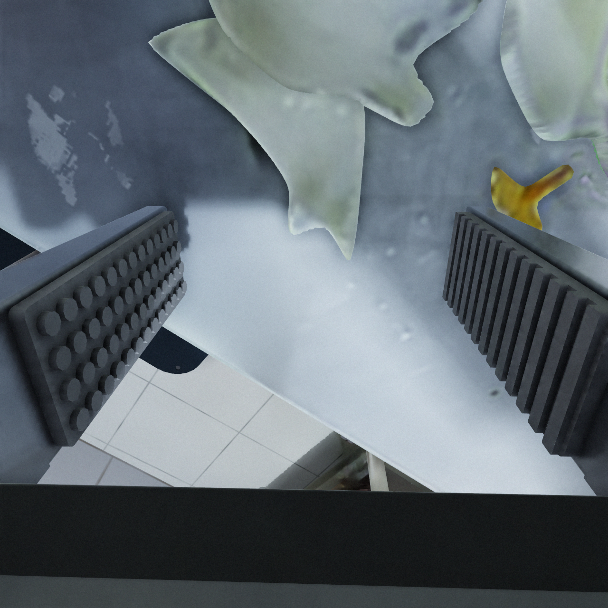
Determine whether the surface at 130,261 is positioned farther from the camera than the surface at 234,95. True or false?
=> false
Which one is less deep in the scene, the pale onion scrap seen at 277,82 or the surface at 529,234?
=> the surface at 529,234
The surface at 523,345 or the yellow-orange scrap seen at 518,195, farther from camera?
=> the yellow-orange scrap seen at 518,195
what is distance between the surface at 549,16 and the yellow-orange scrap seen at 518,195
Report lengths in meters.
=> roughly 0.041m
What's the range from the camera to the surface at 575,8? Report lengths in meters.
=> roughly 0.082m
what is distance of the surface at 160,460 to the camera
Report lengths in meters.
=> roughly 1.478m
